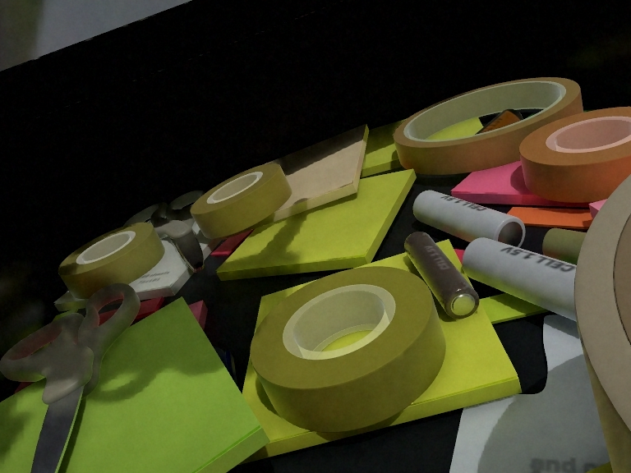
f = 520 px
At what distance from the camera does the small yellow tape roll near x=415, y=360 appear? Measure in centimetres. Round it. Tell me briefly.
In camera coordinates, the small yellow tape roll near x=415, y=360 has a depth of 13cm.

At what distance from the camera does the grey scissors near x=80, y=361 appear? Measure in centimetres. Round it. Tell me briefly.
In camera coordinates, the grey scissors near x=80, y=361 has a depth of 17cm.

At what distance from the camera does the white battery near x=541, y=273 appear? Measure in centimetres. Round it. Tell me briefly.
In camera coordinates, the white battery near x=541, y=273 has a depth of 14cm.

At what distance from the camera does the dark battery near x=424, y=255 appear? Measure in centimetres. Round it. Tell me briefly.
In camera coordinates, the dark battery near x=424, y=255 has a depth of 17cm.

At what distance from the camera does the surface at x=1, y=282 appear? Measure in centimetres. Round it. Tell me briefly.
In camera coordinates, the surface at x=1, y=282 has a depth of 24cm.

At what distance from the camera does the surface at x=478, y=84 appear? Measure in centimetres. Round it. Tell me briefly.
In camera coordinates, the surface at x=478, y=84 has a depth of 38cm.

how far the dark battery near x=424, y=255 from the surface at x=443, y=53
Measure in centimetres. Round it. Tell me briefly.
The estimated distance from the surface at x=443, y=53 to the dark battery near x=424, y=255 is 24cm.

